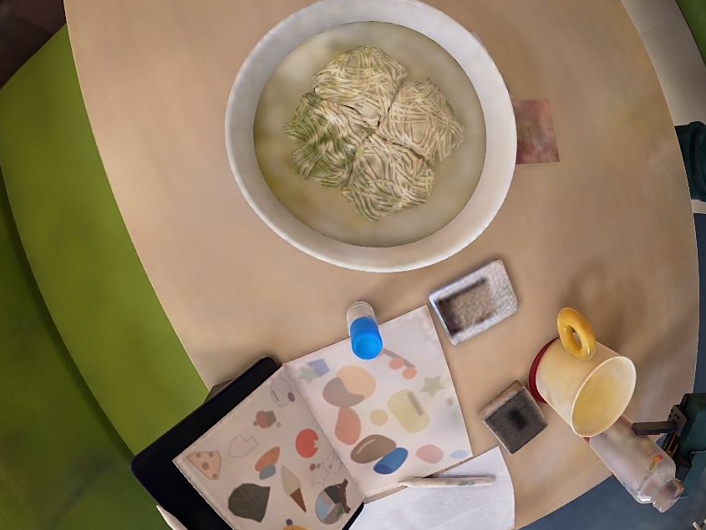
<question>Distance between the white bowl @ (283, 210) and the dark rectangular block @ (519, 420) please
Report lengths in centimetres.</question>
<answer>35.4 centimeters</answer>
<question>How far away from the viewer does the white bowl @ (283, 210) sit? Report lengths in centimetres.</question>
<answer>24.4 centimeters</answer>
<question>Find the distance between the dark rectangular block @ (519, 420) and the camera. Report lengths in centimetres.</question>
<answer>35.5 centimeters</answer>
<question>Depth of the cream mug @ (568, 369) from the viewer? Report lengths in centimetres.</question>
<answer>30.3 centimeters</answer>
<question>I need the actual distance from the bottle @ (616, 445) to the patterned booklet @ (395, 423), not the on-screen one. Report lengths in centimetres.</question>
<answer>27.9 centimeters</answer>
